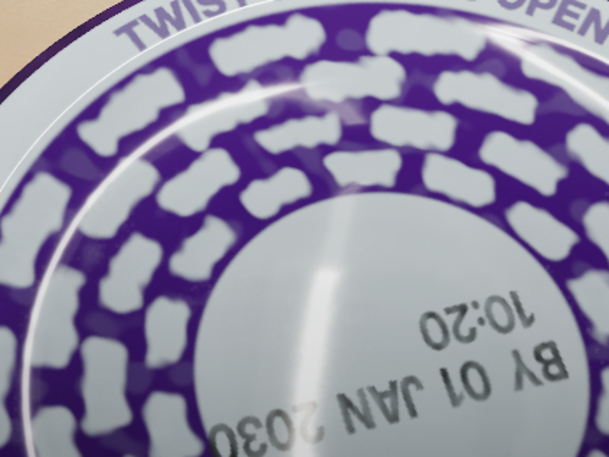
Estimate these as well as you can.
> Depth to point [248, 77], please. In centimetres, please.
7.2 centimetres.
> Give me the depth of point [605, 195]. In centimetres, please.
7.0 centimetres.
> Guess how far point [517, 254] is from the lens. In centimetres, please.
6.7 centimetres.
